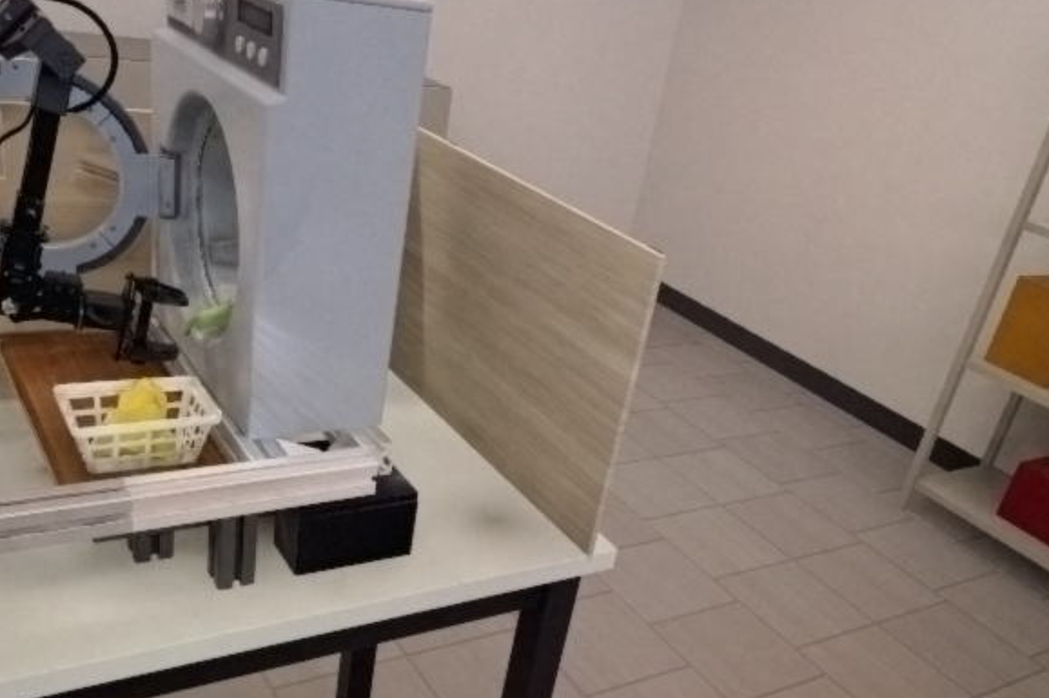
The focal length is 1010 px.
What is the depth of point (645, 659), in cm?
232.6
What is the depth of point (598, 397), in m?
1.150
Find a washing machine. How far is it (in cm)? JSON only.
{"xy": [314, 40], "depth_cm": 88.6}
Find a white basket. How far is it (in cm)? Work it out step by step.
Pixel: (102, 466)
Edge pixels: (69, 430), (221, 417)
Size in the image = √((221 − 69)² + (430 − 417)²) = 153 px
True size ≈ 14.5 cm
Depth = focal length × true size ÷ size in the image = 1010 × 14.5 ÷ 153 = 95.7 cm
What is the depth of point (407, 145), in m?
0.982
